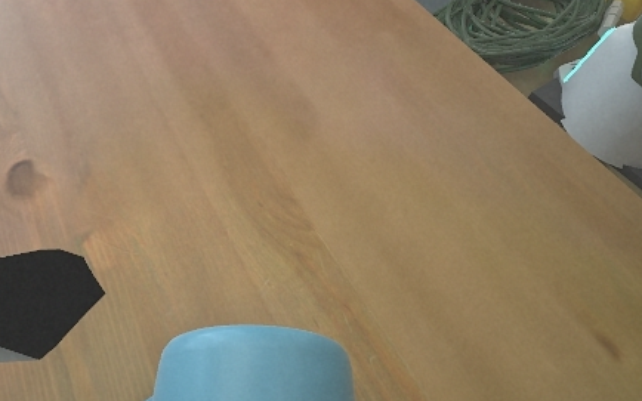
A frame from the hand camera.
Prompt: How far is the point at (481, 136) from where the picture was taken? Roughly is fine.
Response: 0.30 m

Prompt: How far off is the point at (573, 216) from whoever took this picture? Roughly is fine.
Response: 0.28 m

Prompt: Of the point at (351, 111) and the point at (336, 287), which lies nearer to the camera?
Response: the point at (336, 287)

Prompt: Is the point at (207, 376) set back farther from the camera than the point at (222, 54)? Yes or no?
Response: no

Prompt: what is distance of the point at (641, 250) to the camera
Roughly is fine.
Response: 0.27 m

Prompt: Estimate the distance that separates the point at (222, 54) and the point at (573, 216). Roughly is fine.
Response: 0.27 m

